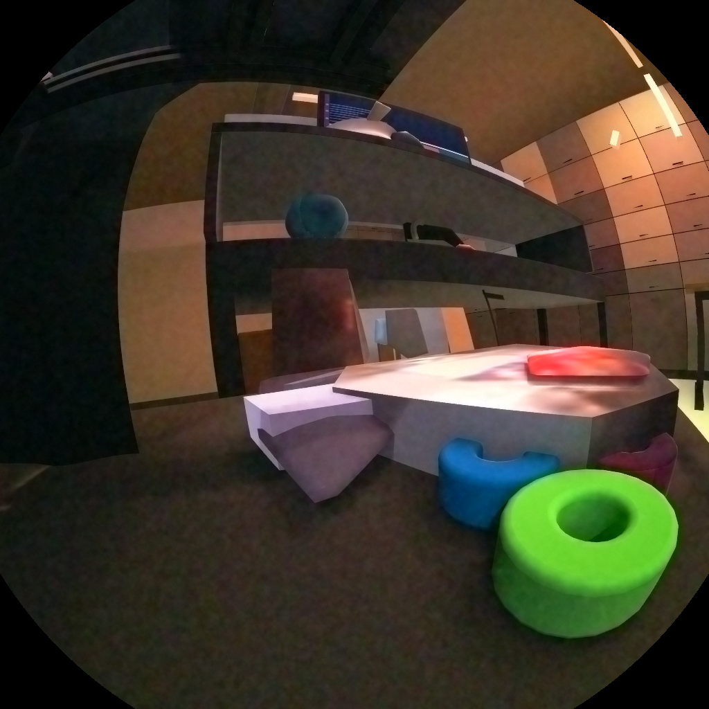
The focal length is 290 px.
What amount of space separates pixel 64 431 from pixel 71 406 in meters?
0.016

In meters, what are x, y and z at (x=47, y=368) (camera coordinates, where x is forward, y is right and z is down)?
(0.095, -0.174, 0.008)

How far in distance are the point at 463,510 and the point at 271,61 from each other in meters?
0.222

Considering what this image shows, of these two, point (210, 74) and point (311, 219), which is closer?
point (210, 74)

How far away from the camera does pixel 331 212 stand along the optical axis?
16.40 inches

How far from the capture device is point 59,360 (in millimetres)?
100

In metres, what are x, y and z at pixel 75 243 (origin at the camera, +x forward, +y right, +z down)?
(0.101, -0.161, -0.064)

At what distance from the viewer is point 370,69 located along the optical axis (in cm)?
11.6

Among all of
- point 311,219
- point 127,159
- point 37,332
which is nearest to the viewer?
point 37,332

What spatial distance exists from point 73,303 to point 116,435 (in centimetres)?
8.1

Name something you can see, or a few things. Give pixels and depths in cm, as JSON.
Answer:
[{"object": "dark teal rounded container", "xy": [326, 209], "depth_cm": 41.2}, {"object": "green ring", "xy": [550, 550], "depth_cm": 3.0}]

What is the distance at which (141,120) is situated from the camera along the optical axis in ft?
0.367

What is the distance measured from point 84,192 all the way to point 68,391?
12.0 cm

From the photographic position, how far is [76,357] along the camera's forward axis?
0.356ft

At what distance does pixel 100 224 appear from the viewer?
0.358 feet

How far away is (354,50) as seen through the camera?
0.100m

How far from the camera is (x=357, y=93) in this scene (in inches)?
6.00

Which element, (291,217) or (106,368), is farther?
(291,217)
